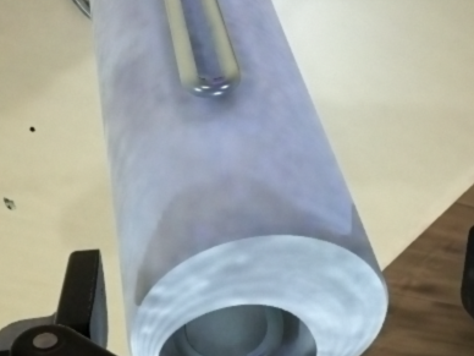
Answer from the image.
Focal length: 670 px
### how far left or right do the fingers have to go to be in line with the paper towel holder at 220,39
Measure in m. Format: JSON Positive means right.
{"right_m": -0.010}

### Gripper-to-point at 348,54 alignment offset, please. Measure in m. Format: JSON Use signs: + is right and up.
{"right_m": 0.110, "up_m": 0.004}

### Horizontal alignment with the point at 462,47 requires moving which way, left or right? Format: JSON
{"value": "right"}

### Current distance from fingertips to the point at 282,323, in m? Format: JSON
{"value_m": 0.038}

### Along the approach direction, how far must the gripper still advance to reach the paper towel holder at 220,39, in m? Format: JSON
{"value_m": 0.040}

